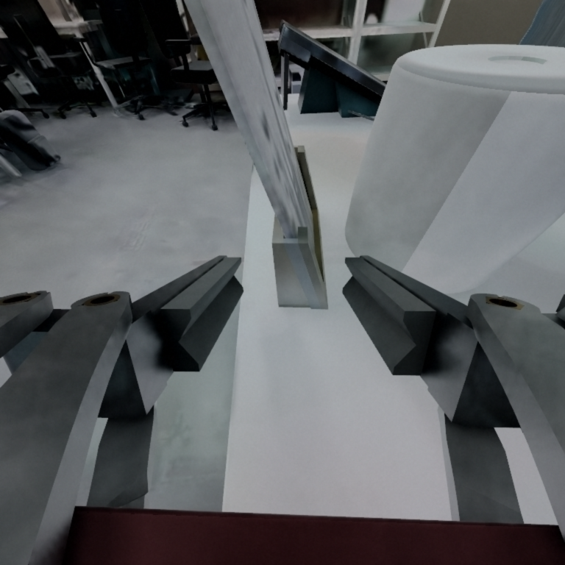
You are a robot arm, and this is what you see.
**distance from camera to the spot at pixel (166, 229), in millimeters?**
Measured from the camera, the spot at pixel (166, 229) is 1412 millimetres away.

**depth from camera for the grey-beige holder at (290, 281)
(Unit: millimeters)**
The camera sees the grey-beige holder at (290, 281) at a depth of 119 millimetres.

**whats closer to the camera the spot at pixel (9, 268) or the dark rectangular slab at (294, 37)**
From the camera's viewpoint, the closer of the spot at pixel (9, 268) and the dark rectangular slab at (294, 37) is the dark rectangular slab at (294, 37).

